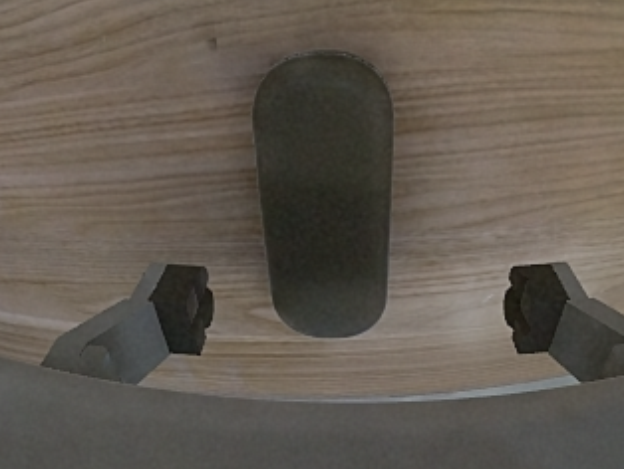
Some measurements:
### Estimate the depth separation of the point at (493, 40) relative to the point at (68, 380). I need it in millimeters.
About 123 mm.

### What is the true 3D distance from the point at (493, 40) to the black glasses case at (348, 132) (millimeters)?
About 85 mm.

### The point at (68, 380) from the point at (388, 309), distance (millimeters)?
About 237 mm.

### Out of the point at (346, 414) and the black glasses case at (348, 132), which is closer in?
The point at (346, 414).

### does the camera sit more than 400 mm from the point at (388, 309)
No.

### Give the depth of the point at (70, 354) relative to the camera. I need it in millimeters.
About 88 mm.

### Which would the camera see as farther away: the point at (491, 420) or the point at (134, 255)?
The point at (134, 255).

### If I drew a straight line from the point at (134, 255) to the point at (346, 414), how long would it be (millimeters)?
About 250 mm.

